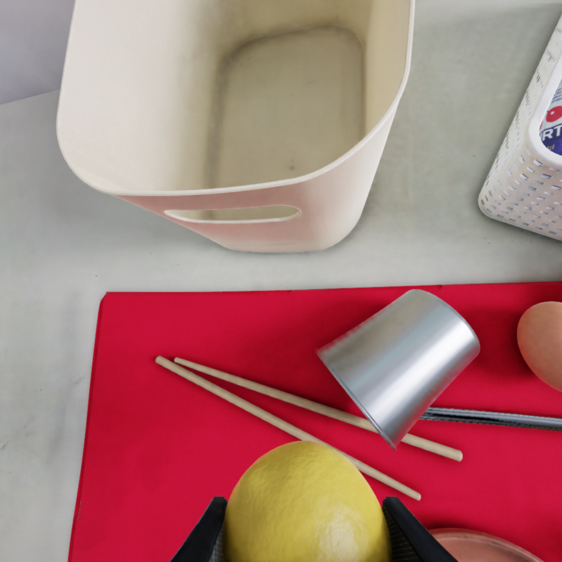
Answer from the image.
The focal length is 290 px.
whether the silver knife at (535, 423) is farther from the viewer than the silver metal cup at (377, 358)
Answer: yes
Give me the depth of the wooden chopstick at (266, 390). [inches] Tell me briefly.
Answer: 9.3 inches or so.
Which one is more in the foreground, the spot at (113, 527) or the white woven basket at (506, 170)? Tell me briefly.
Answer: The white woven basket at (506, 170) is nearer.
Where along the depth axis is the spot at (212, 411), counting from the camera? [inches] Tell me briefly.
Answer: It's 9.9 inches away.
